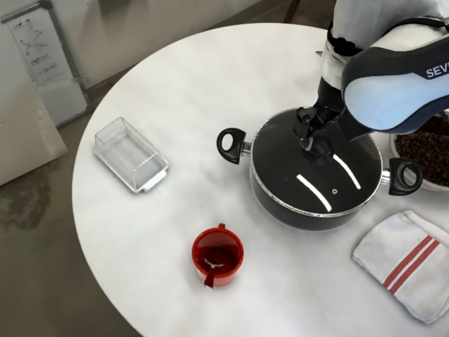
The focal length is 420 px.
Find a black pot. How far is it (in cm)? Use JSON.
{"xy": [299, 220], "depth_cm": 77.2}
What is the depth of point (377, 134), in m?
0.96
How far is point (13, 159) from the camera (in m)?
1.72
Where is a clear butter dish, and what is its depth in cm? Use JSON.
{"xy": [159, 176], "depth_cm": 90.2}
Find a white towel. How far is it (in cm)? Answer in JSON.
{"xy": [421, 254], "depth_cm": 78.4}
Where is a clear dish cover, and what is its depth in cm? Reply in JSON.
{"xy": [123, 160], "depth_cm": 86.2}
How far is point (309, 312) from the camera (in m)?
0.75
